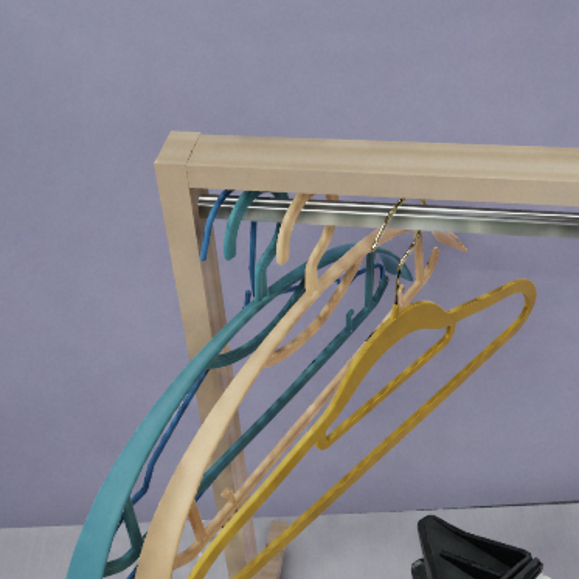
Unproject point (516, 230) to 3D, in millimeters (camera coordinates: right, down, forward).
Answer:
(128, -33, 488)

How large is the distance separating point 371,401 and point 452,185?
0.179m

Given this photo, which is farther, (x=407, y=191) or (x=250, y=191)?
(x=250, y=191)

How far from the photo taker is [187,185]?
0.492 m

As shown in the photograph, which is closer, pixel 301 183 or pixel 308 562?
pixel 301 183

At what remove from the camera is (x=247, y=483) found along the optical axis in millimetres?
582

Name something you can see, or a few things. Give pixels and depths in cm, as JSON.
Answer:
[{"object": "teal hanger", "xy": [93, 556], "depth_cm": 49.1}, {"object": "wooden clothes rack", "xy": [216, 154], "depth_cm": 49.2}, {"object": "yellow hanger", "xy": [424, 320], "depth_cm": 58.6}]

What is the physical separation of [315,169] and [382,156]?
3.9 cm

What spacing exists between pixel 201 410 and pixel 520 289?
11.04 inches

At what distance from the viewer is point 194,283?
1.772ft

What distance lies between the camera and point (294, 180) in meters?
0.479

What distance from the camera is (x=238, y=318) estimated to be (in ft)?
1.795

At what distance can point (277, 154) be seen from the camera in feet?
1.601

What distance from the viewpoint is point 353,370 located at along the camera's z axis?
538 millimetres

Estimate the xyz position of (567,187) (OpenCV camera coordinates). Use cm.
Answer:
(14.5, -5.4, 45.4)

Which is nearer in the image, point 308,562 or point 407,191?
point 407,191

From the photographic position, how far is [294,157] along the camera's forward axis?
0.485 meters

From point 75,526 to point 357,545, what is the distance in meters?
0.337
